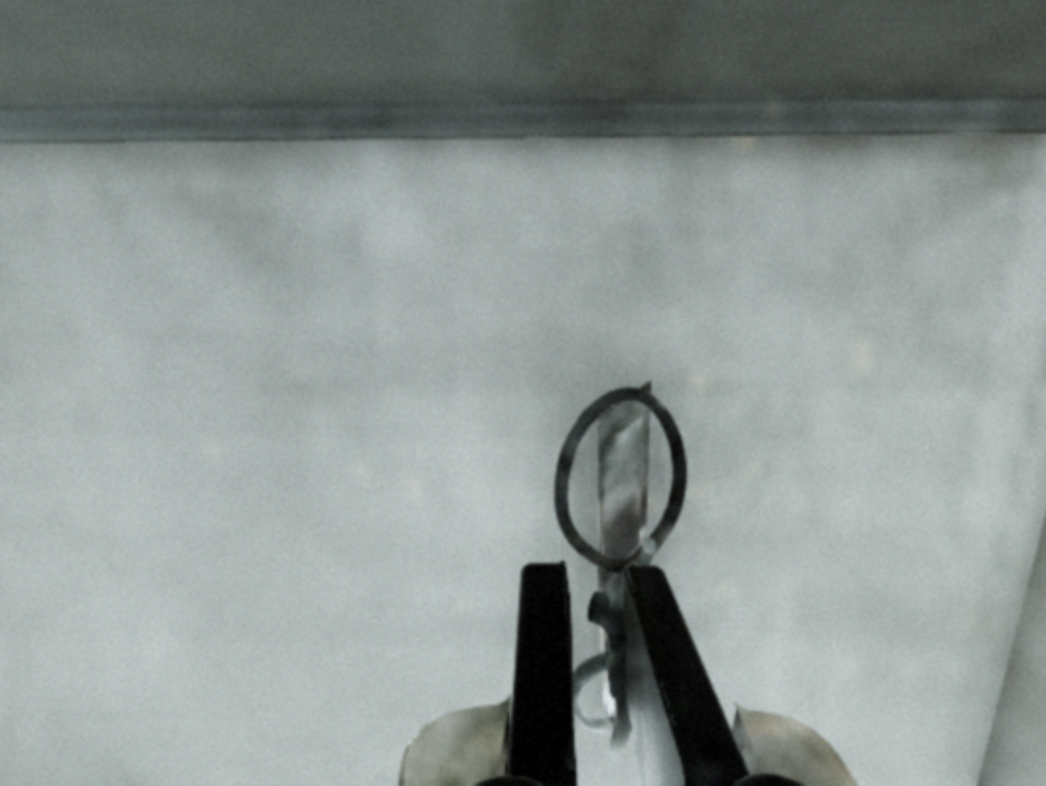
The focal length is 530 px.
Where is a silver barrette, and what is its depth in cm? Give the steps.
Pixel: (618, 496)
Endpoints: (620, 387), (620, 757)
Span in pixels = 757 - 387 = 370 px
Actual span ≈ 6.1 cm
Distance from the camera = focal length × actual span / span in pixels = 530 × 6.1 / 370 = 8.7 cm
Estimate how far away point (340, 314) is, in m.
0.114
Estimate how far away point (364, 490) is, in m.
0.124
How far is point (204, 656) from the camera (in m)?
0.136
